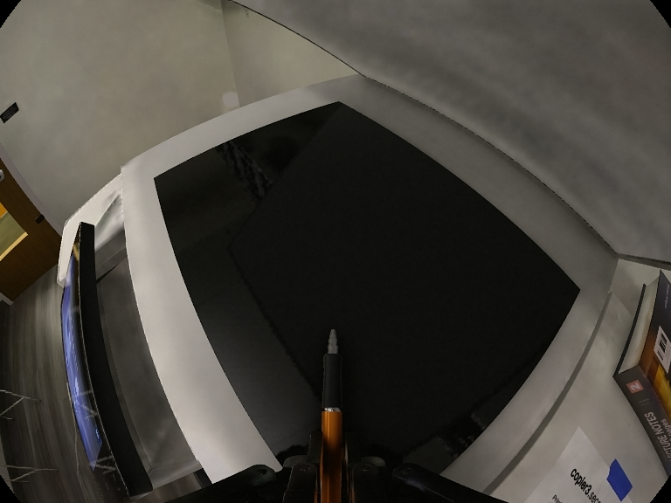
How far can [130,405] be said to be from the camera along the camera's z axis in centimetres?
18.0

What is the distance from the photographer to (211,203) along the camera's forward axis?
0.28 meters

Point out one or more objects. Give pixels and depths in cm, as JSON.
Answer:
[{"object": "pen", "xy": [335, 411], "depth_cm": 14.6}]

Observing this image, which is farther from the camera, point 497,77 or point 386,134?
point 386,134

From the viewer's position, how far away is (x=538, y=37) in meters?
0.06

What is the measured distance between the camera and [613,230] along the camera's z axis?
0.18m

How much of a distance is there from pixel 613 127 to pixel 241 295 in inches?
10.54

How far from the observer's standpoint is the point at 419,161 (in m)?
0.32

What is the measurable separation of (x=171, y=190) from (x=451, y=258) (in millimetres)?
322

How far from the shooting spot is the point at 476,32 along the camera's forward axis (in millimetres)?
95

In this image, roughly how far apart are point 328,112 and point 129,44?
1610 millimetres

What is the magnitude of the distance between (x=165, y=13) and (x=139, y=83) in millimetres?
457

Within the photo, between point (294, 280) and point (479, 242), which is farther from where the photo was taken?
point (479, 242)

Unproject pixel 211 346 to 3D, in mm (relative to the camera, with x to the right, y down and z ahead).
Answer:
(-96, 73, 192)

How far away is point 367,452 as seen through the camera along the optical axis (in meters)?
0.15

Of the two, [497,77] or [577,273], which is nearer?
[497,77]

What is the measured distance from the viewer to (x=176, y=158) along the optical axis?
1.105ft

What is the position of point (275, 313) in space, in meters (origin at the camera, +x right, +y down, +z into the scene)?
(-0.047, 0.048, 0.209)
